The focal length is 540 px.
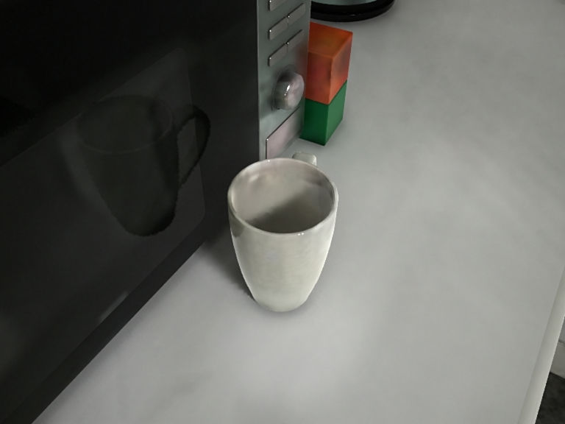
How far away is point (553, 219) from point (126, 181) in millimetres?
366

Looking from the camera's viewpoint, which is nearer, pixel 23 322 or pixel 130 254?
pixel 23 322

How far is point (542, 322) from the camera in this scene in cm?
40.2

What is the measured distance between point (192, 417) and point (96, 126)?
0.196m

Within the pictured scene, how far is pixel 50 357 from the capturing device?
317 mm

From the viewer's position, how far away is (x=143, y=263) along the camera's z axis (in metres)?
0.362

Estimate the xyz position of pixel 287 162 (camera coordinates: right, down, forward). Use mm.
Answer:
(3, -34, 368)

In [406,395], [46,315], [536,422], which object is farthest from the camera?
[536,422]

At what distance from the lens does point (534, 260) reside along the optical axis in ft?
1.449

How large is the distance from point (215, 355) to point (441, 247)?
20.6 centimetres

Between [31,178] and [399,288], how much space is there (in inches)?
10.98

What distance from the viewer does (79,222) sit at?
29.1 centimetres

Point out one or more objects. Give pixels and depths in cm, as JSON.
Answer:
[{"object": "tall white mug", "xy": [280, 224], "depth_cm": 40.8}]

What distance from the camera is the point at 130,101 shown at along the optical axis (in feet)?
0.941

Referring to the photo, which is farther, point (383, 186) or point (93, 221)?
point (383, 186)

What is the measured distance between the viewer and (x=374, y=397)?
360mm

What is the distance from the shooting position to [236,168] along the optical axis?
0.424 metres

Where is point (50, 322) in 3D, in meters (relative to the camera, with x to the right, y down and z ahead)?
(-0.131, 0.062, 0.304)
